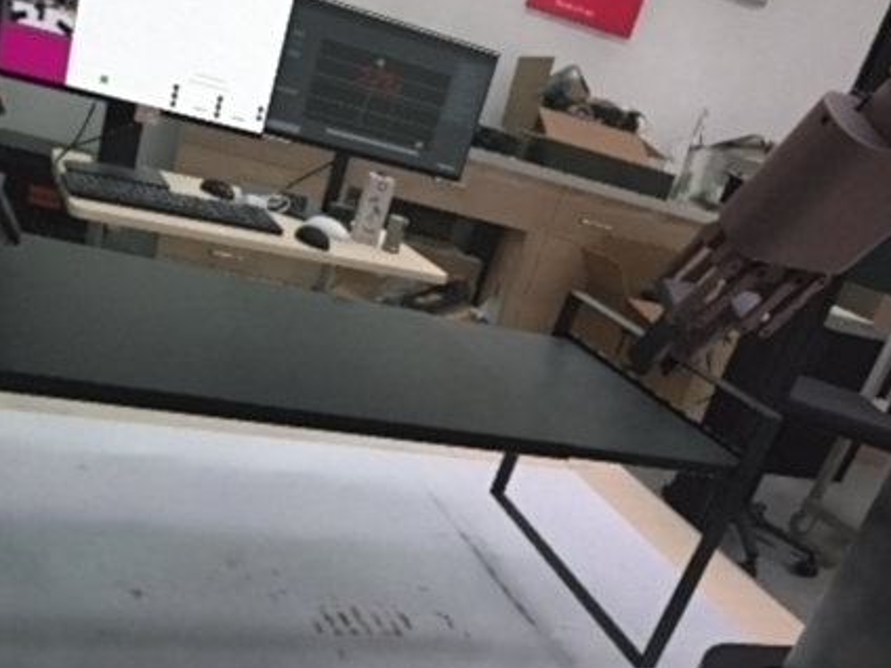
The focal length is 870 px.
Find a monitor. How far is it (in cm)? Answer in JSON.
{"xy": [391, 89], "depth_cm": 204.5}
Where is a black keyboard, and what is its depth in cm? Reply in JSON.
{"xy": [154, 202], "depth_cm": 167.9}
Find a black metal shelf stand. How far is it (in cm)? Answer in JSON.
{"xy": [494, 379], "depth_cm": 52.5}
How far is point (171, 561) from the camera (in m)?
0.58
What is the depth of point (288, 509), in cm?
68.9
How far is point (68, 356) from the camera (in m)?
0.38
